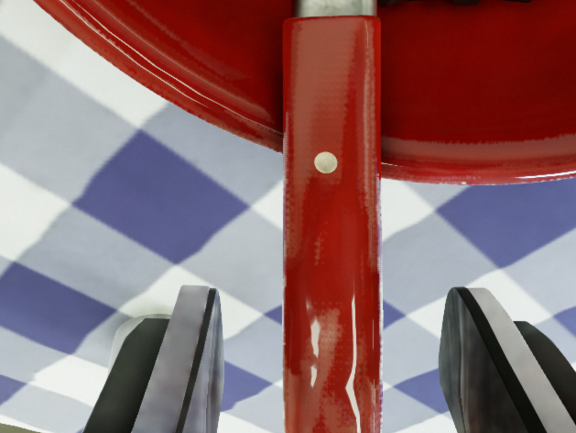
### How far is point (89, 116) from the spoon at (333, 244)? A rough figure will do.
10 centimeters

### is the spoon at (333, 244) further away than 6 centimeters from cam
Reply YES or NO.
YES

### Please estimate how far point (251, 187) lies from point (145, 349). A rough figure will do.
9 centimeters

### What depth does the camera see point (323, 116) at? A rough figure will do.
7 centimeters

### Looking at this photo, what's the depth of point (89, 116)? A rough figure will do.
14 centimeters

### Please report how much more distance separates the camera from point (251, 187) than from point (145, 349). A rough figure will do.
8 centimeters

